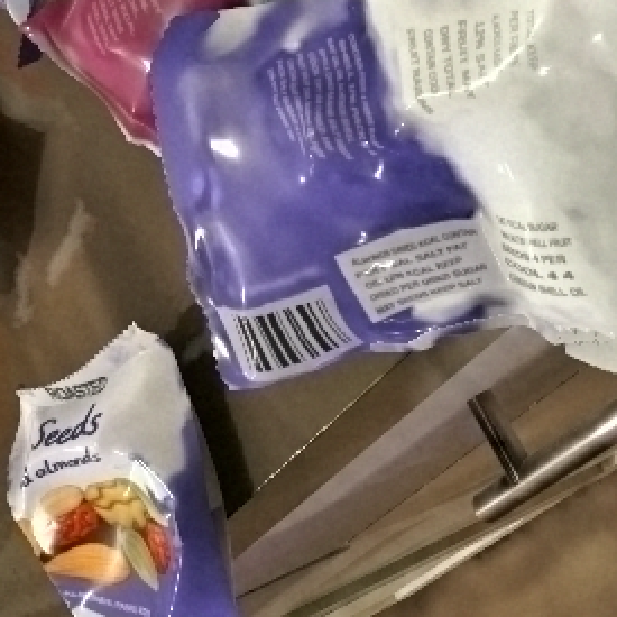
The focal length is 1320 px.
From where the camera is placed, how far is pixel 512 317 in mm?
246

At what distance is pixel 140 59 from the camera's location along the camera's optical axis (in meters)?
0.278

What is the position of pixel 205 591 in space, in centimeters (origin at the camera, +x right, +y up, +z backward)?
(-2.5, -7.0, -33.3)

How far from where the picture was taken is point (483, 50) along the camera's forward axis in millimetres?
206

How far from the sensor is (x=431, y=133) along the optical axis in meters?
0.220

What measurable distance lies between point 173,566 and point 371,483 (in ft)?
0.635

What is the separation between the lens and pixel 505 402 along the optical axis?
1.639 ft

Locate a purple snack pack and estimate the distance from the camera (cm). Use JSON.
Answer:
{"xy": [162, 588], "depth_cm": 34.1}

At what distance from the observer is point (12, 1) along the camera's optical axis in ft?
1.077

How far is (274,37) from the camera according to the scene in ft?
0.777

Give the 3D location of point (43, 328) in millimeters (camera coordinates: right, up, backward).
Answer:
(-84, -6, -425)

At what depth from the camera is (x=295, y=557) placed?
2.063 feet
